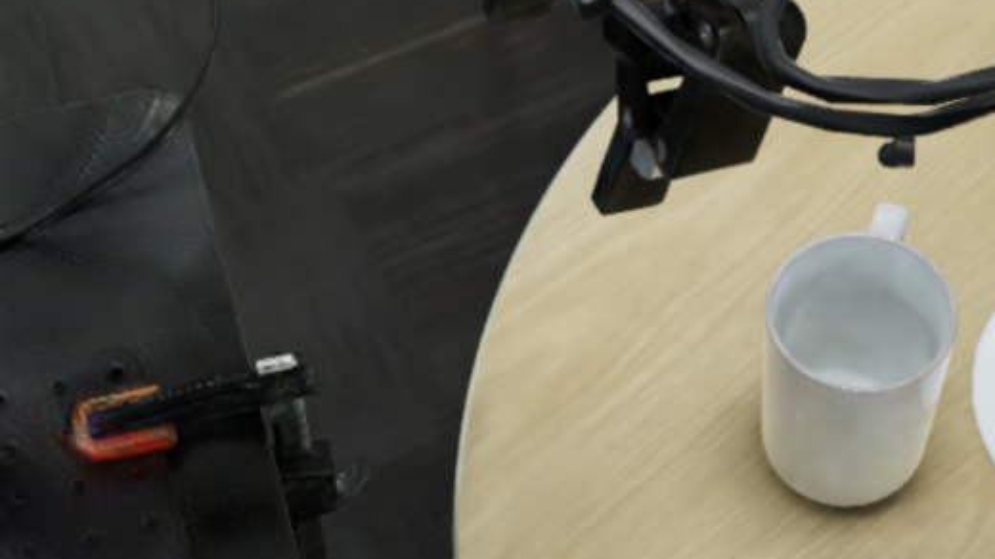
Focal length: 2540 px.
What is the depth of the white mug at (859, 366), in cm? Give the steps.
True size ≈ 13.7 cm
Edge pixels: (857, 504), (862, 231)
Size in pixels = √((862 - 857)² + (504 - 231)²) = 273 px
Depth = focal length · true size / size in pixels = 2540 · 13.7 / 273 = 127.5 cm
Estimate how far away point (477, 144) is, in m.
2.303
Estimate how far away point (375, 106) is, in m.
2.328
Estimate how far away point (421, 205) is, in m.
2.261
